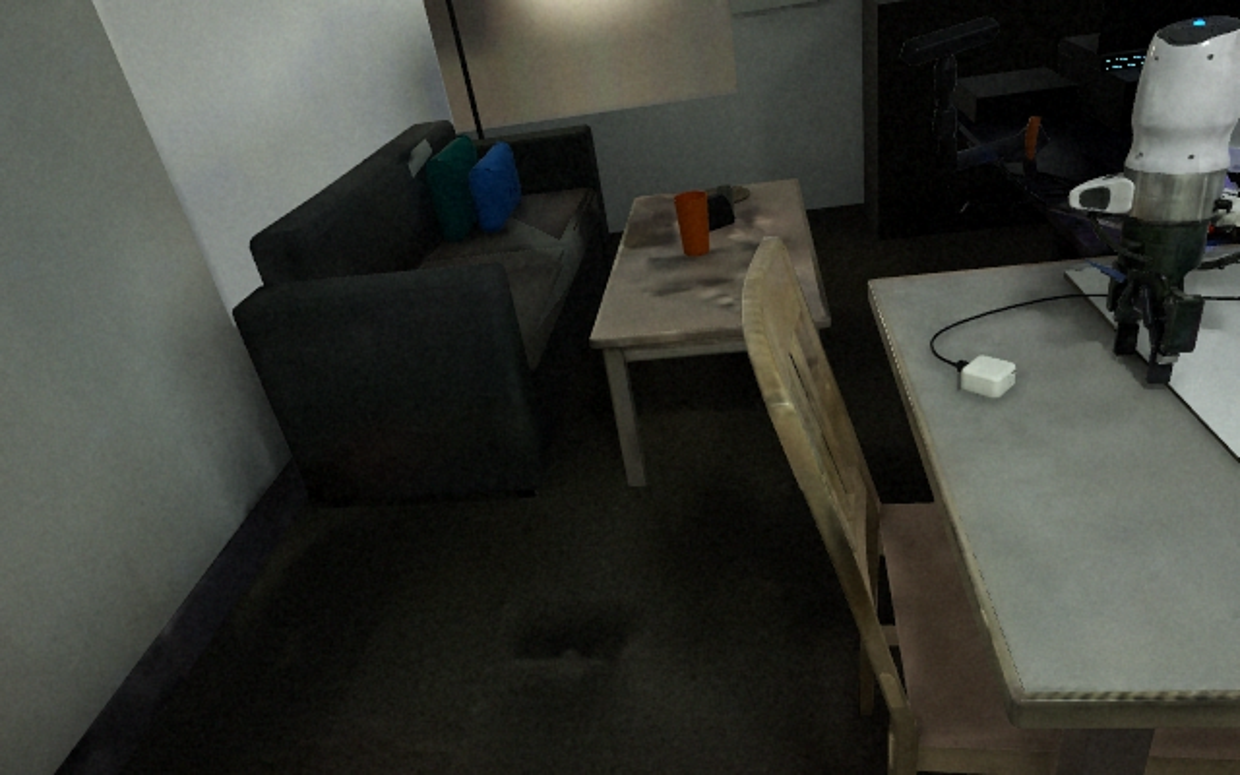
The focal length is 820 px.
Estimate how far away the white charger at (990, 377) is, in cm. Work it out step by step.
Physical size ≈ 5.9 cm
Endpoints: (961, 370), (1014, 383)
Size in the image = √((1014 − 961)² + (383 − 370)²) = 55 px
Depth = focal length × physical size ÷ size in the image = 820 × 5.9 ÷ 55 = 88.0 cm
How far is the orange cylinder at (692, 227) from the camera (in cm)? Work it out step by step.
Physical size ≈ 17.6 cm
Endpoints: (690, 191), (694, 255)
Size in the image = √((694 − 690)² + (255 − 191)²) = 64 px
Depth = focal length × physical size ÷ size in the image = 820 × 17.6 ÷ 64 = 225.5 cm
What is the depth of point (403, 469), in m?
2.132
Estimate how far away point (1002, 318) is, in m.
1.063
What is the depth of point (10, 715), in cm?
140.1
